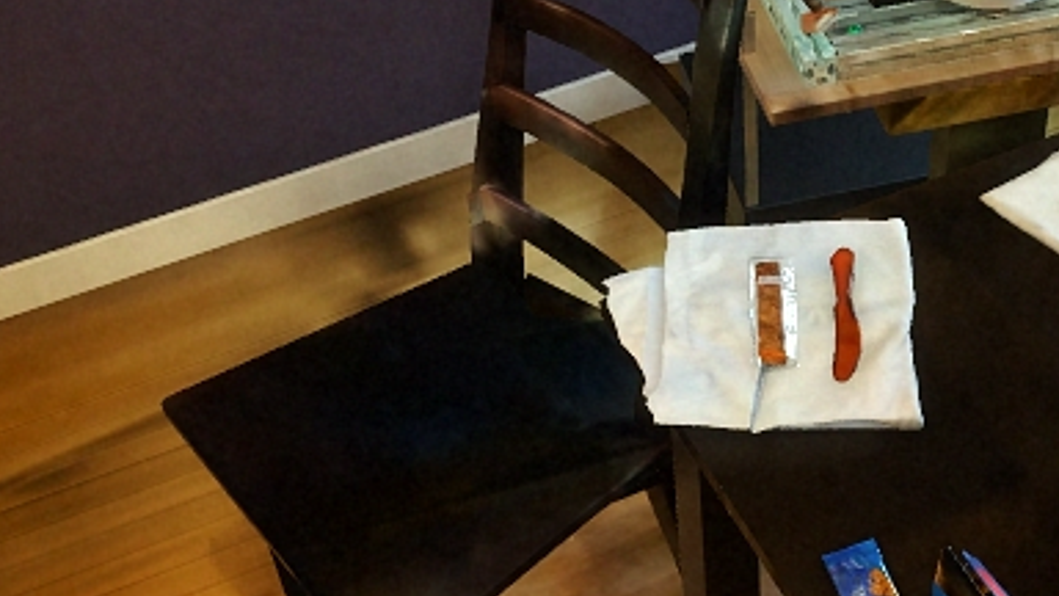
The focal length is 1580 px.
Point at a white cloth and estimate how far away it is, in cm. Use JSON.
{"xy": [690, 382], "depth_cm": 144.6}
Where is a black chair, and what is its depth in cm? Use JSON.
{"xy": [459, 393], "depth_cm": 190.6}
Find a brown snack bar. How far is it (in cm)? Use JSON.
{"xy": [768, 307], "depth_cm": 147.9}
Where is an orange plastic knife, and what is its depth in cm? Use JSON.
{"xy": [845, 304], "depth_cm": 149.1}
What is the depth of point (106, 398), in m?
2.58
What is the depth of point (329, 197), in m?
2.86
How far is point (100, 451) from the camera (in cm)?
249.5
